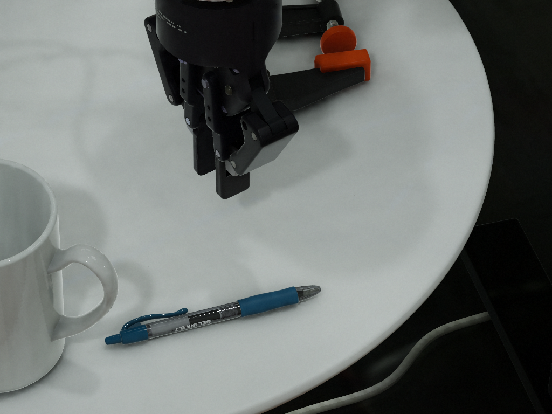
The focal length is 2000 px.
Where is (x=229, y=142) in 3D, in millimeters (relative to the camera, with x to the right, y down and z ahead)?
(-29, -39, 1226)

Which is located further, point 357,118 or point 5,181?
point 357,118

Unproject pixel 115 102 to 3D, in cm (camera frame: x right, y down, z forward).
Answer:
(-11.4, -7.4, 141.7)

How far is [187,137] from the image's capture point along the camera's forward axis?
1391 mm

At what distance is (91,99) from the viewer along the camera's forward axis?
141.9cm

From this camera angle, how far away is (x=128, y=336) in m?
1.252

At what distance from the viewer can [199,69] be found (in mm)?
1213

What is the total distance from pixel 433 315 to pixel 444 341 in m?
0.040

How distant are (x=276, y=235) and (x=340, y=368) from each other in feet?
0.385

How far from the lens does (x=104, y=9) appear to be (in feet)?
4.880

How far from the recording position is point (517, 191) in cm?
237.9

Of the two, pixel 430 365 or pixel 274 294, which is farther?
pixel 430 365

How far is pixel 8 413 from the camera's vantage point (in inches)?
48.04

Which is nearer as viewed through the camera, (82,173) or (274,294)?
(274,294)

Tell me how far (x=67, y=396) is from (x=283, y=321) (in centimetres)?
14.6

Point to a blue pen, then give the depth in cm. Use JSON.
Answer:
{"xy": [167, 326], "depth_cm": 125.7}

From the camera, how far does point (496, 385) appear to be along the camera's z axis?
2177 millimetres

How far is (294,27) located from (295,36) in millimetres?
14
